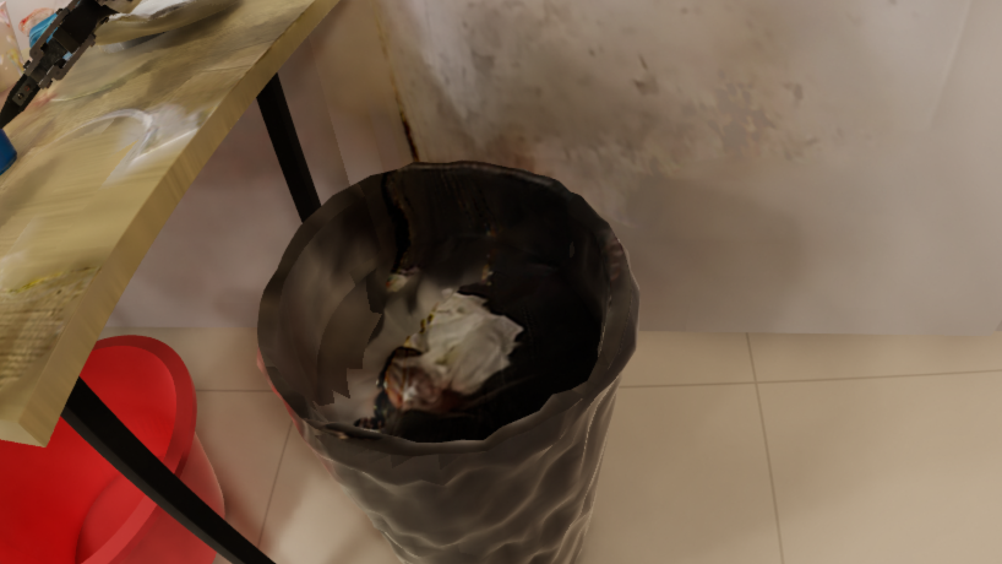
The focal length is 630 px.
How much is the width of the black trash bin? Roughly is fine. Answer: 36 cm
Estimate depth: the black trash bin. Roughly is fine. Answer: 74 cm
